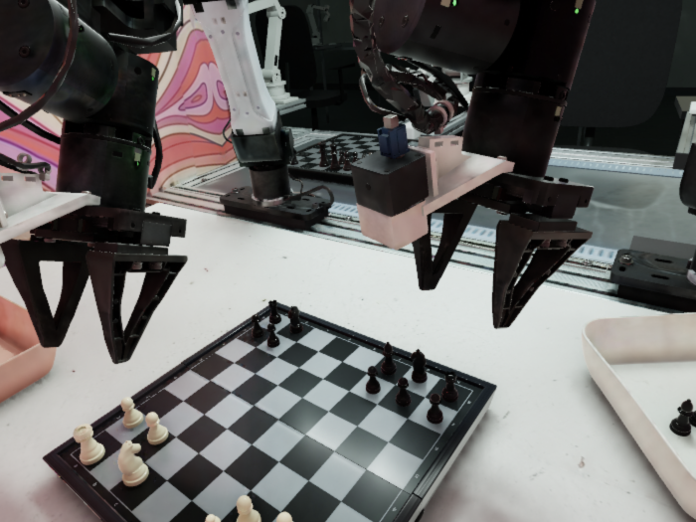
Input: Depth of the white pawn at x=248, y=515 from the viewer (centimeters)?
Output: about 29.4 cm
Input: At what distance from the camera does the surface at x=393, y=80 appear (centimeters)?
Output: about 23.3 cm
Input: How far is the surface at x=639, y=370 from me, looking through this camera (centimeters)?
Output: about 42.8 cm
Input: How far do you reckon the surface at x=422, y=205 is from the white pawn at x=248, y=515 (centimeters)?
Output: about 21.0 cm
